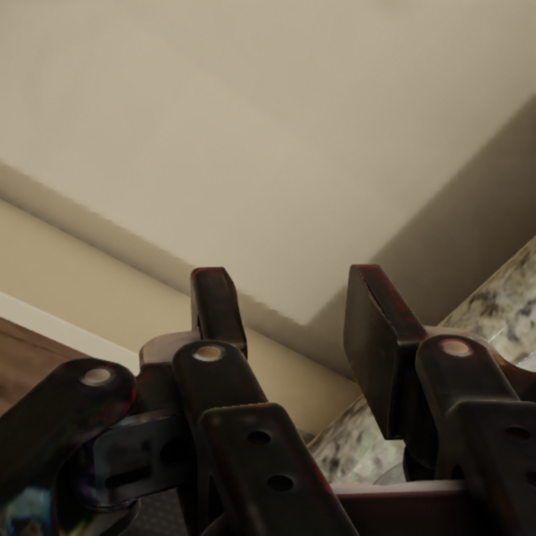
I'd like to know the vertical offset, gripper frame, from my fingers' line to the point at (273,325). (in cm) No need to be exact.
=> down by 14
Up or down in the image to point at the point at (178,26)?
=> up
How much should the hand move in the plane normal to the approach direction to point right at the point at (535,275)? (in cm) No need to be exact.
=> right by 12, then down by 5
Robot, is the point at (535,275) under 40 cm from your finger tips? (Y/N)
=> Y
